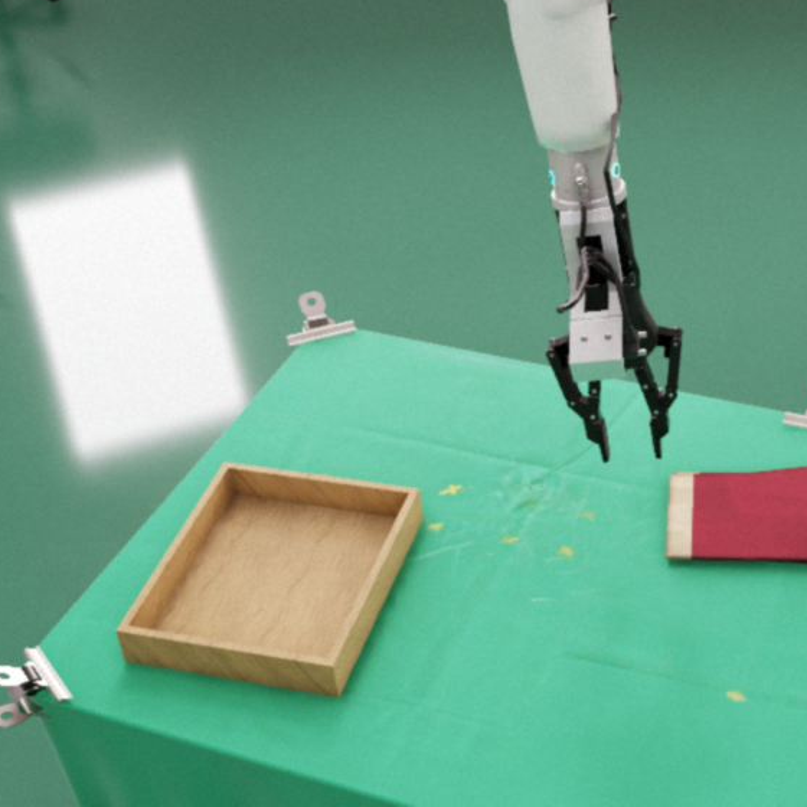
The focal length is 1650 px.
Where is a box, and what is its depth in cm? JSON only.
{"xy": [260, 556], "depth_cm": 156.1}
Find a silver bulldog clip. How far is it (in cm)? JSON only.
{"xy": [36, 680], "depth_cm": 143.3}
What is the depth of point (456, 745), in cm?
137.4
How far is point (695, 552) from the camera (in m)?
1.534
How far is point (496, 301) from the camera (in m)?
3.121
